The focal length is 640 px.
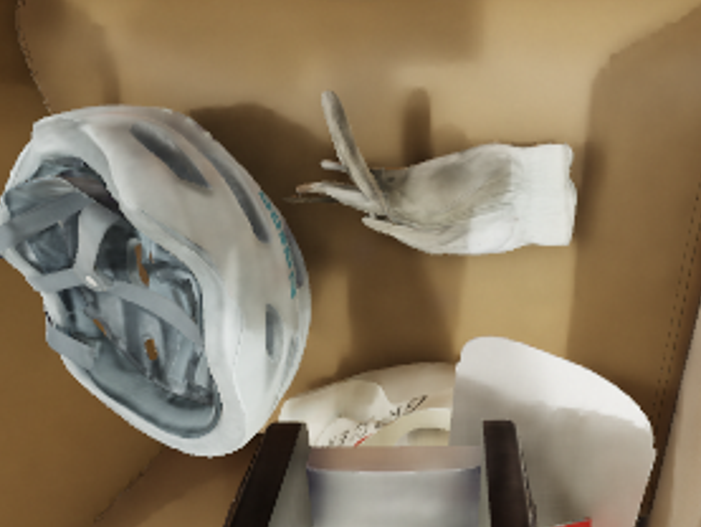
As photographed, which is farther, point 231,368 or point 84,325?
point 84,325

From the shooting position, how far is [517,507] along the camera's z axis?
0.092 metres

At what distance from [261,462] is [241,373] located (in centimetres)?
31.1

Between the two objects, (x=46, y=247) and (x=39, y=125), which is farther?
(x=46, y=247)

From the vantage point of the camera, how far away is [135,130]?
0.417 m

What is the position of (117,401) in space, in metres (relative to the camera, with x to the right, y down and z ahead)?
(-0.169, 0.102, 0.514)

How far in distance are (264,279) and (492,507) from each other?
1.080 ft

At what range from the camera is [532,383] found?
0.385 ft

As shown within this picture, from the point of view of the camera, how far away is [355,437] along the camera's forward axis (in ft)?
1.516

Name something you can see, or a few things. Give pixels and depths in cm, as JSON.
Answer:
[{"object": "grey bicycle helmet", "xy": [203, 236], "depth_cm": 39.1}]

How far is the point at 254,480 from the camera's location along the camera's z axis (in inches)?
4.08

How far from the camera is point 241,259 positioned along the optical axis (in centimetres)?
40.1

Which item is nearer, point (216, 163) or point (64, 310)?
point (216, 163)

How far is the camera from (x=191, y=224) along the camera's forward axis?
38.8 cm

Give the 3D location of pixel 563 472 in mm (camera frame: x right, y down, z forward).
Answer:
(41, 40, 119)

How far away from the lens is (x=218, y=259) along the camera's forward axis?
1.293 ft

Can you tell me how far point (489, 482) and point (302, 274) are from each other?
0.384m

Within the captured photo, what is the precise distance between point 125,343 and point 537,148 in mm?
355
